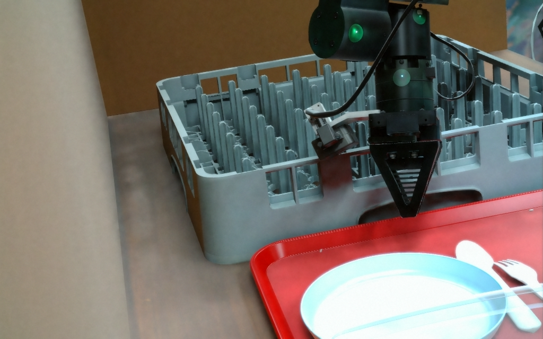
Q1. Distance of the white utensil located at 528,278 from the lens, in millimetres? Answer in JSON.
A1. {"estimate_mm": 791}

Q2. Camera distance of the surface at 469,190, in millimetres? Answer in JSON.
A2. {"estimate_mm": 982}

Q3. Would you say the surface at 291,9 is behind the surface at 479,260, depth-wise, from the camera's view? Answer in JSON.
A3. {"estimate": true}

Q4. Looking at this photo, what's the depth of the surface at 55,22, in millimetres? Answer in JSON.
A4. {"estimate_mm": 694}

